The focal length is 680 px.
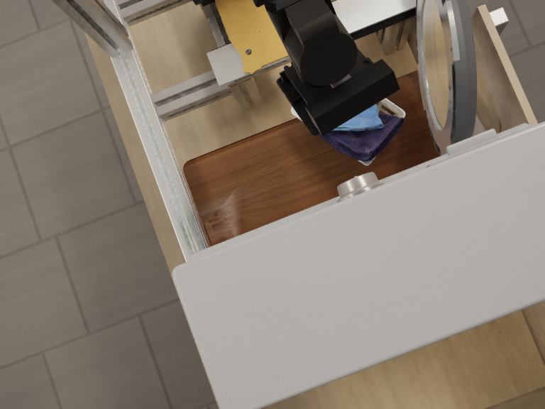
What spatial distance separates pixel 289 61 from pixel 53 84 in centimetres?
122.7

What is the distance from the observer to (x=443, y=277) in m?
0.59

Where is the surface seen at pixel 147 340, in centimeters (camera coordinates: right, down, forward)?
(-35.7, 39.0, 196.5)

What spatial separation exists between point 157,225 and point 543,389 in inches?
28.31

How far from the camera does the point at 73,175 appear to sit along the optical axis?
2035 mm

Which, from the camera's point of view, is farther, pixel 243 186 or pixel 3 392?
pixel 3 392

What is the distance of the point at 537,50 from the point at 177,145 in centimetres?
119.8

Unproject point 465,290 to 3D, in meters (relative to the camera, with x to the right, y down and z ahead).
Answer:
(0.165, 0.074, 0.587)

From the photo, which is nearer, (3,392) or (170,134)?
(170,134)

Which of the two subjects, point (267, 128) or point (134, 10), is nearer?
point (134, 10)

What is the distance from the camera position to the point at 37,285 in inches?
79.22

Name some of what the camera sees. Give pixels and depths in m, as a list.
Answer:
- washing machine (318, 294): 0.599 m

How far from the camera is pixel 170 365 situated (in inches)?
76.85

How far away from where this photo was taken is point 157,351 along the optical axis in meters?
1.96

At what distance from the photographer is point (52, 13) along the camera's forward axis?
2092 millimetres

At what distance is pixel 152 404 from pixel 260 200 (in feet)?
3.52

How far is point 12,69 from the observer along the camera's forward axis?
6.845 feet

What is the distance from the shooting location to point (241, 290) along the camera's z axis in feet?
1.99
